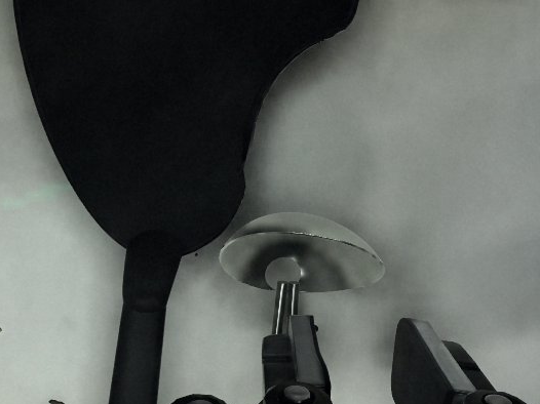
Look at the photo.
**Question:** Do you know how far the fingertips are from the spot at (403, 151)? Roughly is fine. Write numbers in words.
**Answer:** five centimetres

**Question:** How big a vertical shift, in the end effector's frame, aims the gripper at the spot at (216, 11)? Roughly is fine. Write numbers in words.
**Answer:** up by eight centimetres

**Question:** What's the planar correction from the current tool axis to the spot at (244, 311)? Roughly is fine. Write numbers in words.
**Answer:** left by three centimetres, then up by one centimetre

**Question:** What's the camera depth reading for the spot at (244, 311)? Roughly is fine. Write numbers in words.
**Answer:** seventeen centimetres

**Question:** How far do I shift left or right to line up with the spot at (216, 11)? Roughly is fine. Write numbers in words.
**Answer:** left by three centimetres

